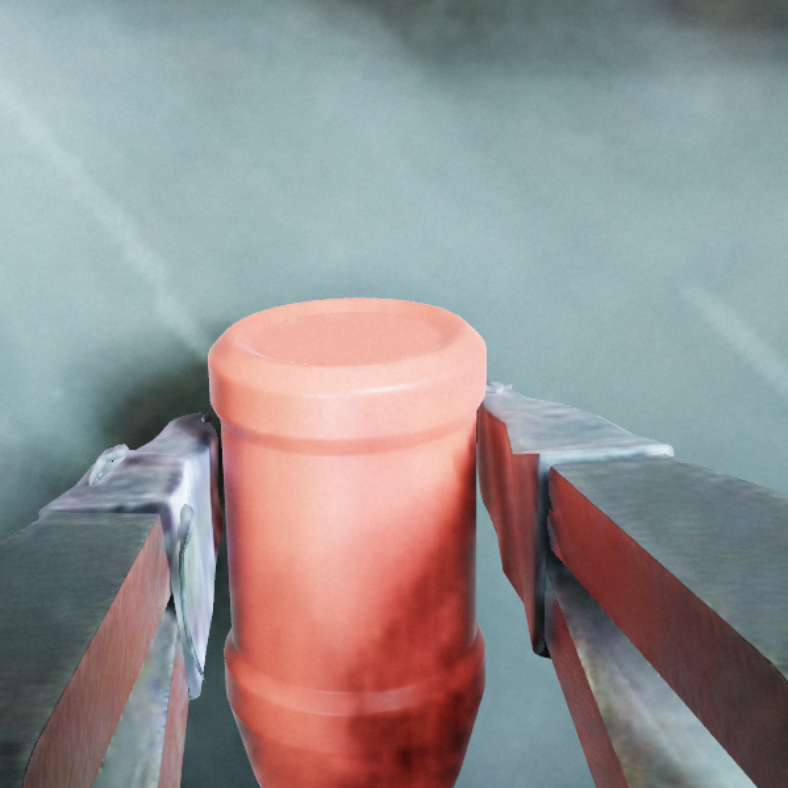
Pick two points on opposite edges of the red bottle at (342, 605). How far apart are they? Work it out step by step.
Real size ≈ 2.7 cm
Endpoints: (230, 605), (476, 605)
Size in pixels = 476 − 230 = 246 px
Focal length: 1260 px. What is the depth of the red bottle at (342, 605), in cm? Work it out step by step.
Depth = focal length × real size ÷ size in pixels = 1260 × 2.7 ÷ 246 = 13.8 cm
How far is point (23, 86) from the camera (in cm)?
17.3
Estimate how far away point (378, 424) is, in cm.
12.4
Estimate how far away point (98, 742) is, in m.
0.092
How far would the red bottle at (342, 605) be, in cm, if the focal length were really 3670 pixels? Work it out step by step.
Depth = focal length × real size ÷ size in pixels = 3670 × 2.7 ÷ 246 = 40.3 cm
